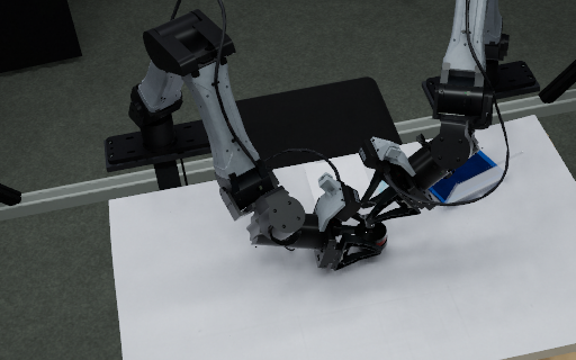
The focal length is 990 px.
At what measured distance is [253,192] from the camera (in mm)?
1530

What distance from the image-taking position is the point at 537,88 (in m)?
1.877

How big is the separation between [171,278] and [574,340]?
0.635 m

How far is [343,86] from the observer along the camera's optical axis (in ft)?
7.320

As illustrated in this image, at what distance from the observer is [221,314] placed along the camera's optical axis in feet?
5.070

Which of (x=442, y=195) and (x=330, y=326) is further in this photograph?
(x=442, y=195)

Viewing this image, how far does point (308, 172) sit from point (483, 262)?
1.186 feet

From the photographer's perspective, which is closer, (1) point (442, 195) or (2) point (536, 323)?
(2) point (536, 323)

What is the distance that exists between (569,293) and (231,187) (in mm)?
545

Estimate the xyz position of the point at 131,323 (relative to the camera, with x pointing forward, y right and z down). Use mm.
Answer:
(1544, -246, 225)

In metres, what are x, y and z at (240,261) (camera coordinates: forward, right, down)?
(1.623, -0.079, 0.134)

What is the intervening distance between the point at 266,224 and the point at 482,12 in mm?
452

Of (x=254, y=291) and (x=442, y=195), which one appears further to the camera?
(x=442, y=195)

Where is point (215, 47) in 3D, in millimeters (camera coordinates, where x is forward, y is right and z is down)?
(1446, -106, -194)

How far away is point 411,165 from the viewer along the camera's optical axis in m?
1.506

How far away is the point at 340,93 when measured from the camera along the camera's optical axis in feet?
7.255

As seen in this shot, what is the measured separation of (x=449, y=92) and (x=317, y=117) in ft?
2.315

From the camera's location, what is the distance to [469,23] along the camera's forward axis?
147.7 cm

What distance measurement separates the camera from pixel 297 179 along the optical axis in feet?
5.758

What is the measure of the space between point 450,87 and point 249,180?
13.30 inches

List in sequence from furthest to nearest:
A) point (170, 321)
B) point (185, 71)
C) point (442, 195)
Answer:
point (442, 195), point (170, 321), point (185, 71)

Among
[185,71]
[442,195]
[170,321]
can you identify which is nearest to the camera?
[185,71]

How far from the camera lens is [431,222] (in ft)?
5.421
